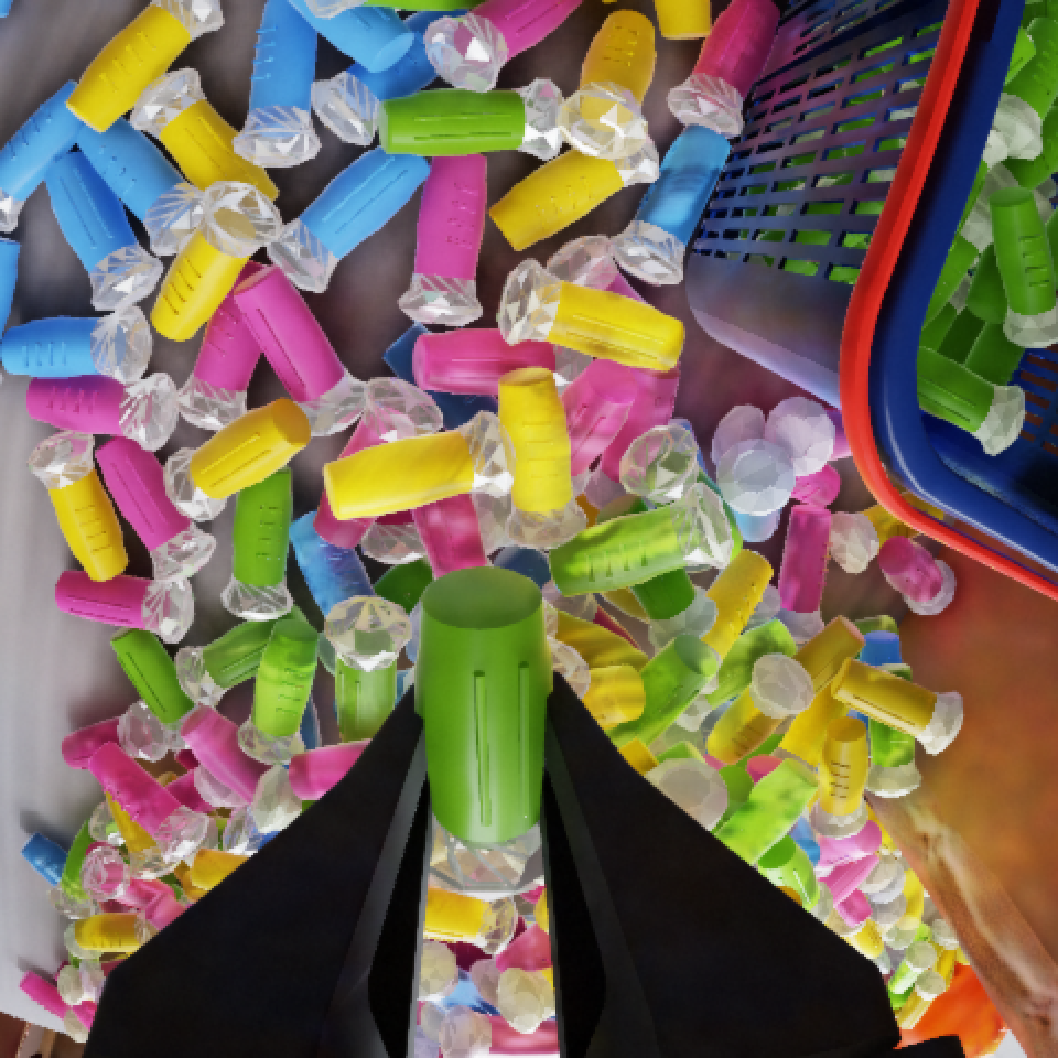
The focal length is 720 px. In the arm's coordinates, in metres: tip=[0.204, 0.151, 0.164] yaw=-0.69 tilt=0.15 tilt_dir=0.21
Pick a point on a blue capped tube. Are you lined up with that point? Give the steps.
Blue capped tube: at (671, 208)
Where the gripper would land: (453, 493)
Error right in the image ≈ 0.069 m
Error up in the image ≈ 0.084 m
Image right, in the arm's axes = (cos(yaw), sin(yaw)) = (cos(-0.69), sin(-0.69)) = (0.771, -0.637)
Image up, in the arm's axes = (-sin(yaw), cos(yaw)) = (0.637, 0.771)
Move = error right · image right + error up · image up = 0.069 · (0.771, -0.637) + 0.084 · (0.637, 0.771) = (0.107, 0.021) m
New position = tip + move = (0.204, 0.151) + (0.107, 0.021) = (0.311, 0.172) m
Distance to move = √(0.107² + 0.021²) = 0.109 m
Lined up (within 0.02 m)? 0.109 ≥ 0.02, so no
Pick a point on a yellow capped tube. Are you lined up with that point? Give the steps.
Yellow capped tube: at (177, 115)
Where the gripper would land: (453, 493)
Error right in the image ≈ -0.081 m
Error up in the image ≈ 0.117 m
Image right, in the arm's axes = (cos(yaw), sin(yaw)) = (cos(-0.69), sin(-0.69)) = (0.771, -0.637)
Image up, in the arm's axes = (-sin(yaw), cos(yaw)) = (0.637, 0.771)
Move = error right · image right + error up · image up = -0.081 · (0.771, -0.637) + 0.117 · (0.637, 0.771) = (0.012, 0.142) m
New position = tip + move = (0.204, 0.151) + (0.012, 0.142) = (0.216, 0.293) m
Distance to move = √(0.012² + 0.142²) = 0.143 m
Lined up (within 0.02 m)? 0.143 ≥ 0.02, so no
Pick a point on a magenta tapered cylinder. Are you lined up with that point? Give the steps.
Magenta tapered cylinder: at (439, 228)
Where the gripper would land: (453, 493)
Error right in the image ≈ -0.002 m
Error up in the image ≈ 0.076 m
Image right, in the arm's axes = (cos(yaw), sin(yaw)) = (cos(-0.69), sin(-0.69)) = (0.771, -0.637)
Image up, in the arm's axes = (-sin(yaw), cos(yaw)) = (0.637, 0.771)
Move = error right · image right + error up · image up = -0.002 · (0.771, -0.637) + 0.076 · (0.637, 0.771) = (0.047, 0.060) m
New position = tip + move = (0.204, 0.151) + (0.047, 0.060) = (0.251, 0.211) m
Distance to move = √(0.047² + 0.060²) = 0.076 m
Lined up (within 0.02 m)? 0.076 ≥ 0.02, so no
